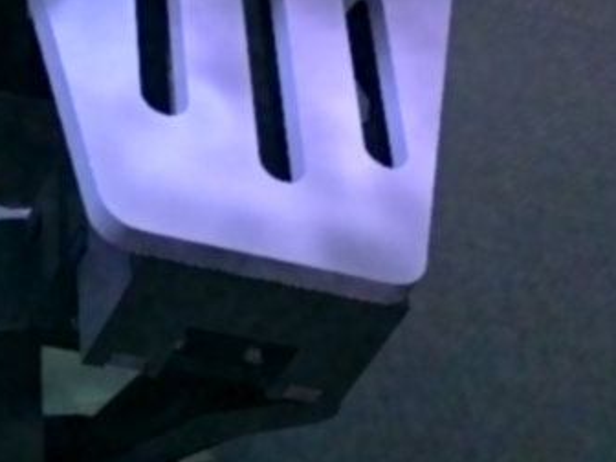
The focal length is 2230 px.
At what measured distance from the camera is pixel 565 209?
0.620 m

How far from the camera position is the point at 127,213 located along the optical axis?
25.9cm

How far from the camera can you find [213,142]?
0.894ft

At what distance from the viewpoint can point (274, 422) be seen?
0.323 metres

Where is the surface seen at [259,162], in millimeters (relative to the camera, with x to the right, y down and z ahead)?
(-6, -8, 274)

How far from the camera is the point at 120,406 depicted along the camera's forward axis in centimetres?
34.3

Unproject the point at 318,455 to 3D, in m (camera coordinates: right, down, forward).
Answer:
(0.003, 0.054, 0.539)

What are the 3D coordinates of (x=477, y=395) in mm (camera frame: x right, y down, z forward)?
(43, 41, 561)

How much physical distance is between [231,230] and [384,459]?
283mm

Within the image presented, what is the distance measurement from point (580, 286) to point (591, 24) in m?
0.122

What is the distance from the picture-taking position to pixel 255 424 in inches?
12.75

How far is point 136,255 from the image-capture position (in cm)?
26.5

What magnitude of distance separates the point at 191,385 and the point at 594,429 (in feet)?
0.819

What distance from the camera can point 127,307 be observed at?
0.269m

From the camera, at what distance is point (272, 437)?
541 mm
